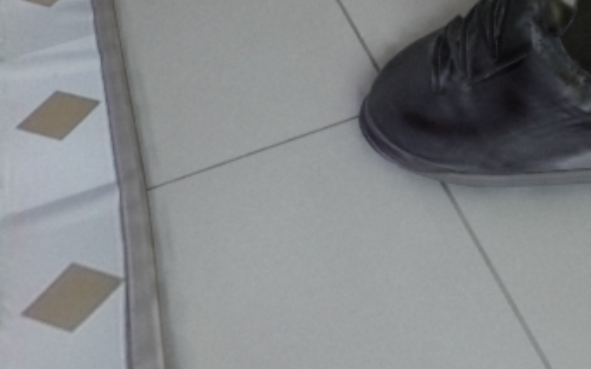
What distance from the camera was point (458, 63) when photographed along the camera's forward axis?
1.797 feet

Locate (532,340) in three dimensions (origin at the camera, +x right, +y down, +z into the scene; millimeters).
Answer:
(123, 81, 486)

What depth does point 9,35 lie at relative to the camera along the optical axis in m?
0.77

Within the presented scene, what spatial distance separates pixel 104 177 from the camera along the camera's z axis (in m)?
0.63

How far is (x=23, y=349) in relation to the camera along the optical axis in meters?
0.54

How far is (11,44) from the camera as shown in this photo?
29.97 inches

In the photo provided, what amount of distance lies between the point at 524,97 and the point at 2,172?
350 millimetres

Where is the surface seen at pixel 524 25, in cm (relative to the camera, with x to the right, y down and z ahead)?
(12.8, -8.9, 52.2)

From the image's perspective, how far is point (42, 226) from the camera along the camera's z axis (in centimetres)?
61.0

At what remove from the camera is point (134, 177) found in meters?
0.62

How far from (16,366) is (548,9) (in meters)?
0.35

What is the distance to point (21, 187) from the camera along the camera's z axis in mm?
640

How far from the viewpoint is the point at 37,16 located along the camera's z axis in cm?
78.2

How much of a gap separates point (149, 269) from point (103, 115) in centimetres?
15.7

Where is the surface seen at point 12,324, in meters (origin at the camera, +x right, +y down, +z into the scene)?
(-0.159, 0.079, 0.557)

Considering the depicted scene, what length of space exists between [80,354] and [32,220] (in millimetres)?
122

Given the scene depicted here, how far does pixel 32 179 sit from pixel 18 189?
11mm
